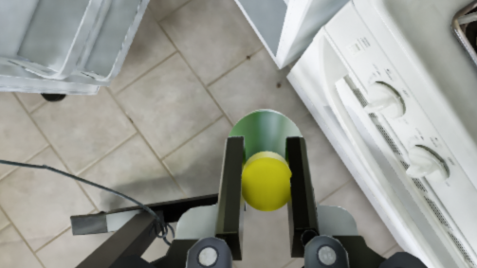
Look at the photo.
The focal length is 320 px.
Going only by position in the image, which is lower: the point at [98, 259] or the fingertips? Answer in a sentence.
The point at [98, 259] is lower in the image.
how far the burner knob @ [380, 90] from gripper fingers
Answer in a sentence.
The straight-line distance between the gripper tips and the burner knob @ [380, 90] is 27.8 cm.
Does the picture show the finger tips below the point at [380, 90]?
Yes.
